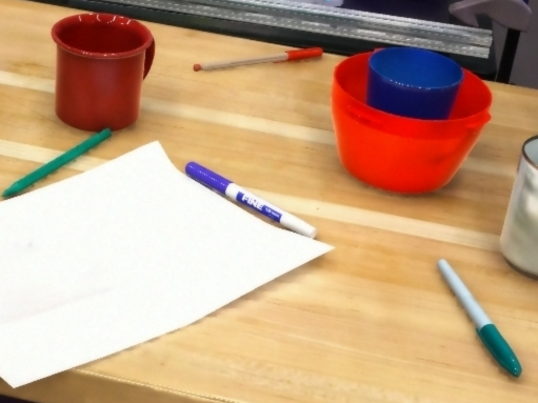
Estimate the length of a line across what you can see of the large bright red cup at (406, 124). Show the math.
True span: about 12.6 cm
Edges: (330, 106), (476, 141)
Span in pixels = sqrt((476 - 330)^2 + (141 - 106)^2) = 150 px
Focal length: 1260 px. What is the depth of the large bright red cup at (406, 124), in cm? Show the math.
Depth = focal length * true span / span in pixels = 1260 * 12.6 / 150 = 105.8 cm
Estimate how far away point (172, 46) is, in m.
1.314
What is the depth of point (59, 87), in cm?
113.5
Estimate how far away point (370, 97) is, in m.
1.081
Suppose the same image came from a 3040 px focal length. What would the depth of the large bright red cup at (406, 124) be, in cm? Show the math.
Depth = focal length * true span / span in pixels = 3040 * 12.6 / 150 = 255.4 cm
